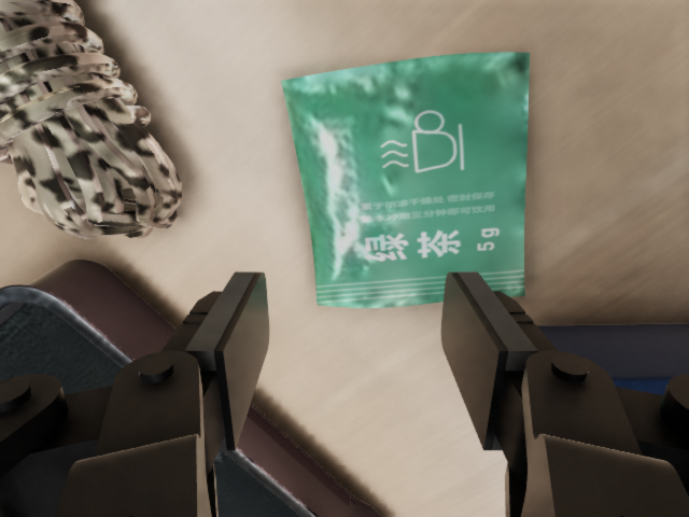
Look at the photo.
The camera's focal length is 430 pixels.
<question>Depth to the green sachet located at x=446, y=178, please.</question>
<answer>6.4 inches</answer>
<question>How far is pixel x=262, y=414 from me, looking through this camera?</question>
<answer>8.4 inches</answer>
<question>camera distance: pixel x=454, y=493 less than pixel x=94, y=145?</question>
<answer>No</answer>
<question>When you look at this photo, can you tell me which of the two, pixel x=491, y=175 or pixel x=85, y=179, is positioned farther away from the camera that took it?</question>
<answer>Pixel x=491, y=175</answer>
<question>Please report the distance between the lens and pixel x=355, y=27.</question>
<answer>5.9 inches</answer>
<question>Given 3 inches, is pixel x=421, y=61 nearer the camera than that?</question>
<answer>No</answer>
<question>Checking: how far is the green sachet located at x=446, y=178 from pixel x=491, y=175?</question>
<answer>0.7 inches</answer>
